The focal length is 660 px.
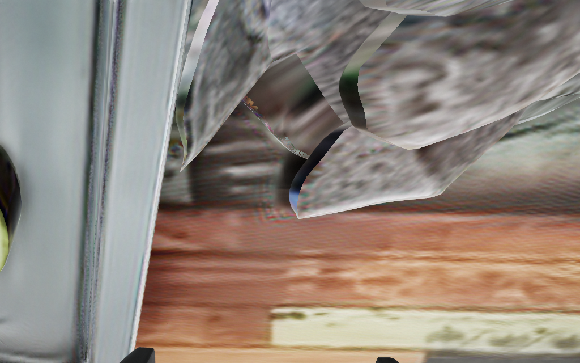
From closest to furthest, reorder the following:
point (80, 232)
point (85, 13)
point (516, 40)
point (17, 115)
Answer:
point (516, 40)
point (85, 13)
point (17, 115)
point (80, 232)

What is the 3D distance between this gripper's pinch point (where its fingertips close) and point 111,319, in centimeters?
9.2

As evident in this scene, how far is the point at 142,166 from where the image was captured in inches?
5.85

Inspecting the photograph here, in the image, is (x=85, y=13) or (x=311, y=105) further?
(x=311, y=105)

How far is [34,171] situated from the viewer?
0.17 m

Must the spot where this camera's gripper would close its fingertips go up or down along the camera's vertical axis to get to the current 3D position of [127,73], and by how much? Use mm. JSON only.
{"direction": "up", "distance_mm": 55}

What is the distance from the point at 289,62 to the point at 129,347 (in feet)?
0.34

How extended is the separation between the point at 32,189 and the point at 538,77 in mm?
133

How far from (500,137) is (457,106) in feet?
0.12

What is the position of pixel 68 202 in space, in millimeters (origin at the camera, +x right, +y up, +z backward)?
(-61, -6, -182)

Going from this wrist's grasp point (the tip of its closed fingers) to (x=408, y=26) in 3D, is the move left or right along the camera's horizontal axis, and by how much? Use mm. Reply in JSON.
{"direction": "right", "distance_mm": 25}

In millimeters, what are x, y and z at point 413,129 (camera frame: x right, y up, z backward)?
(24, 10, -130)

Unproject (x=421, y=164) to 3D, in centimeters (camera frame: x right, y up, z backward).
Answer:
(3.1, 0.4, -15.7)

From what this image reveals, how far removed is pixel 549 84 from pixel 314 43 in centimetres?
5.2

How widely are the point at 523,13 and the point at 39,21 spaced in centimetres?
10.0

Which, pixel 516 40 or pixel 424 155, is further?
pixel 424 155

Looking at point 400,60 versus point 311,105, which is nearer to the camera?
point 400,60

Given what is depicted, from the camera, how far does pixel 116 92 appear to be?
0.14m

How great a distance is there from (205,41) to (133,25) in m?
0.02

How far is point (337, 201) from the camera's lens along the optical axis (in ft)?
0.56

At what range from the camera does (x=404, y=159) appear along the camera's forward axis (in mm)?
156

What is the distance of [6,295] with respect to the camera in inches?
8.40

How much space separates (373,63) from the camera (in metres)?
0.12

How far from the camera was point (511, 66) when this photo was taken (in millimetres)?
112

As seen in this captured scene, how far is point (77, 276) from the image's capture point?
204 mm

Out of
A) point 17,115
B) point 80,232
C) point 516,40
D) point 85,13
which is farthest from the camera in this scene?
point 80,232

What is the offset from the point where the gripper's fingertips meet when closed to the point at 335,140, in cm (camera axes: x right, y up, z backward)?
(1.5, 4.4, -4.7)
